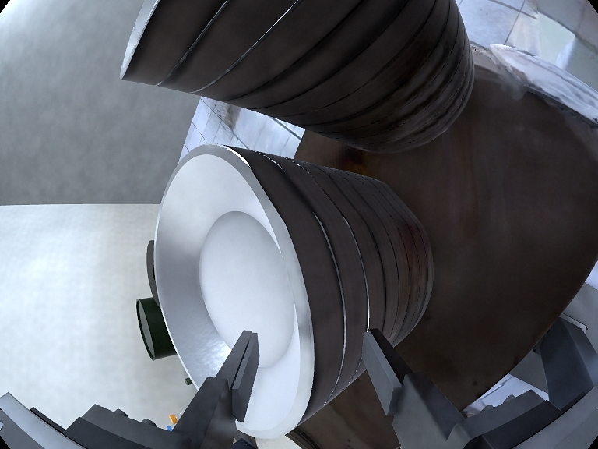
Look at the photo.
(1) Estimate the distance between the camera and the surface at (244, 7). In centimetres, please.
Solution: Around 7.1 cm.
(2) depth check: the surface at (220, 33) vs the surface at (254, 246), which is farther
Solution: The surface at (254, 246).
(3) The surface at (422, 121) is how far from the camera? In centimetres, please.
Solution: Around 19.6 cm.
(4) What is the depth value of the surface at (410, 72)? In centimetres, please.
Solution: Around 13.4 cm.
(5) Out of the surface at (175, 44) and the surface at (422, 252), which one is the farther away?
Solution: The surface at (422, 252).
